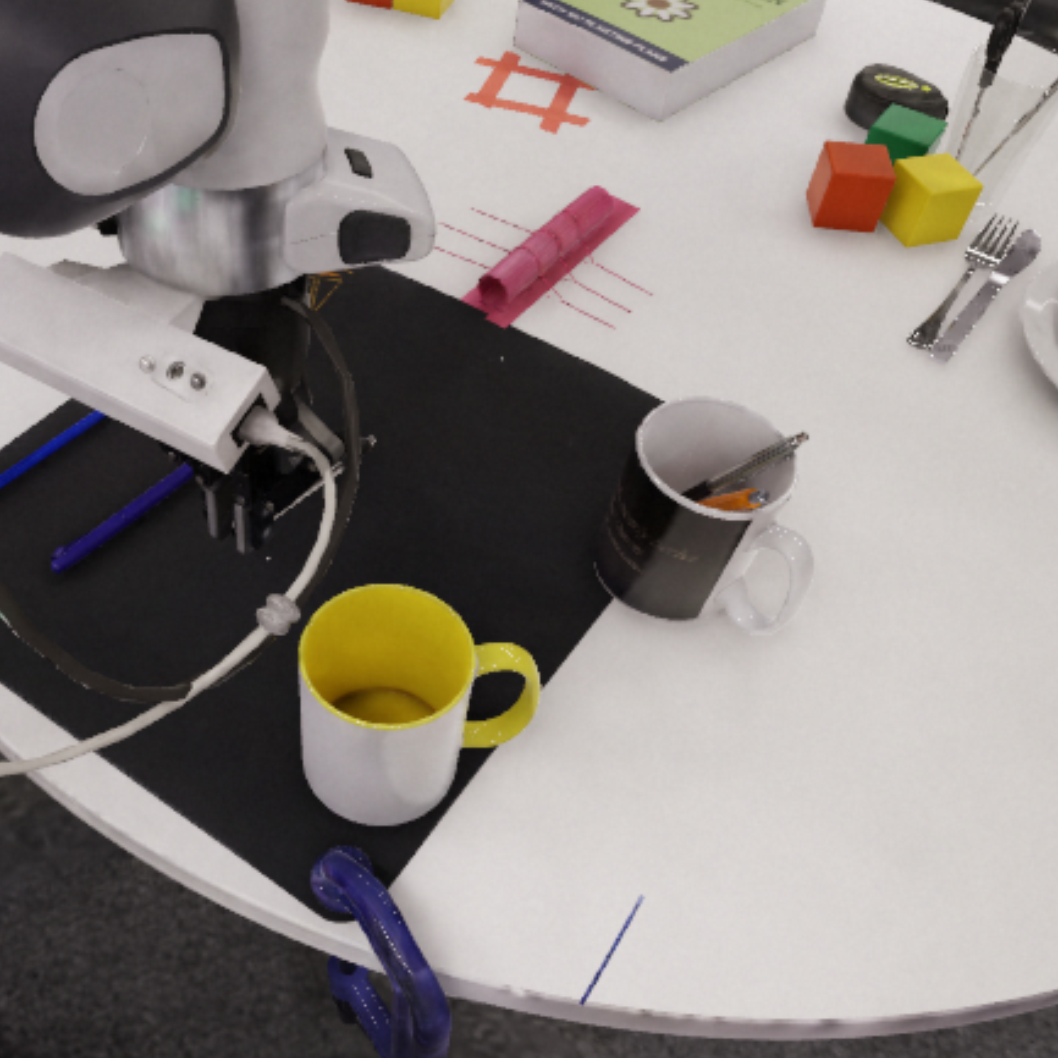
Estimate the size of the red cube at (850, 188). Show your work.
Physical size: about 6.5 cm
Edge pixels: (847, 229), (855, 144)
Apparent size = sqrt((855 - 847)^2 + (229 - 144)^2) = 85 px
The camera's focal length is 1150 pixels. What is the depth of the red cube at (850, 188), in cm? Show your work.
Distance = focal length * physical size / apparent size = 1150 * 6.5 / 85 = 87.9 cm
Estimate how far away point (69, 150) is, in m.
0.345
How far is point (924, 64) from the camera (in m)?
1.109
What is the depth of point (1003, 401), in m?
0.807
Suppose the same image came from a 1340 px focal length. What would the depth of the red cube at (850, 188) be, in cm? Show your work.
Distance = focal length * physical size / apparent size = 1340 * 6.5 / 85 = 102.5 cm
